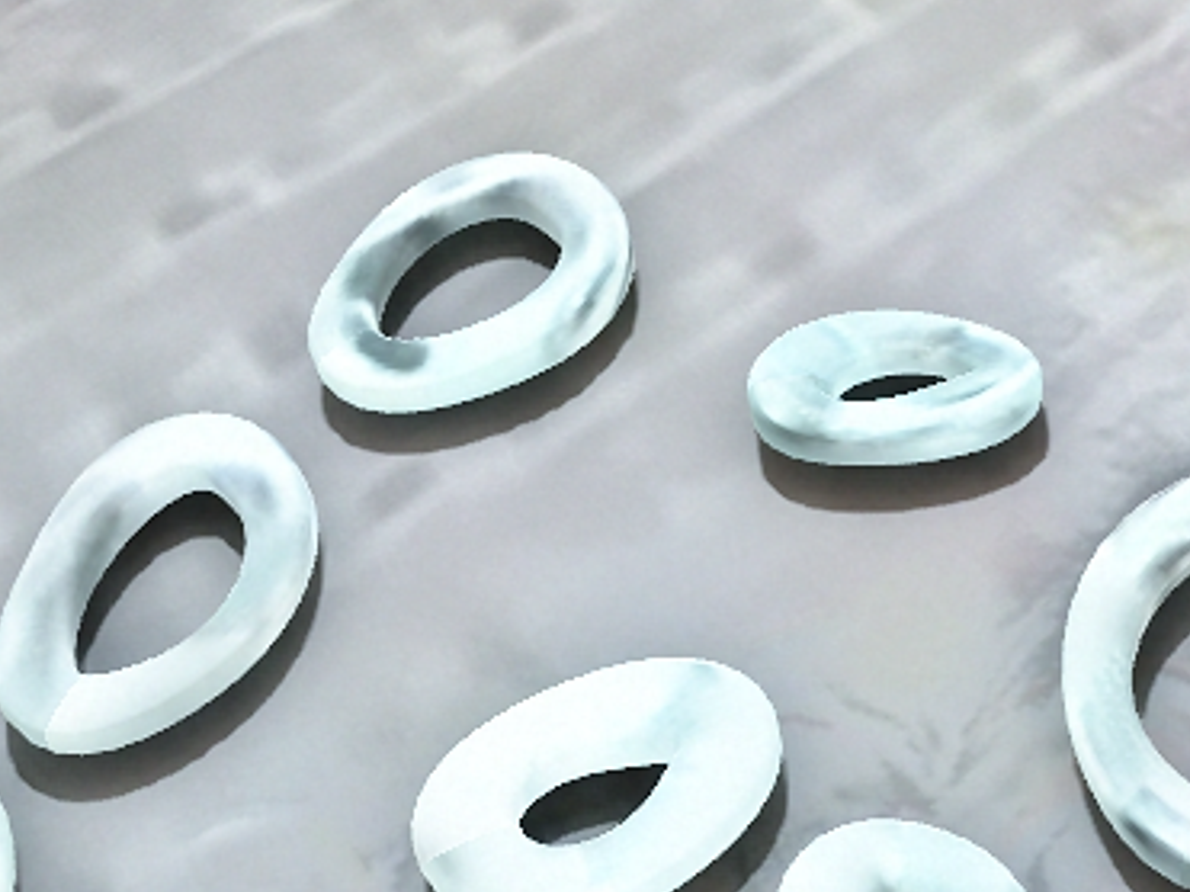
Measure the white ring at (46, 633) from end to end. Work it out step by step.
Real span ~ 4.4 cm
Edges: (13, 723), (285, 451)
Span in pixels = sqrt((285 - 13)**2 + (723 - 451)**2) = 385 px
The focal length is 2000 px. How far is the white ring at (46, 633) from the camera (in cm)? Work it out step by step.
Distance from the camera = focal length * real span / span in pixels = 2000 * 4.4 / 385 = 22.9 cm
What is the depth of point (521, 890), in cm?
20.7
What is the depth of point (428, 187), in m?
0.258
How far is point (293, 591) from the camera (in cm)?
23.2
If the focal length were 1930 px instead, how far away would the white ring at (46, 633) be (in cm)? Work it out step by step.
Distance from the camera = focal length * real span / span in pixels = 1930 * 4.4 / 385 = 22.1 cm
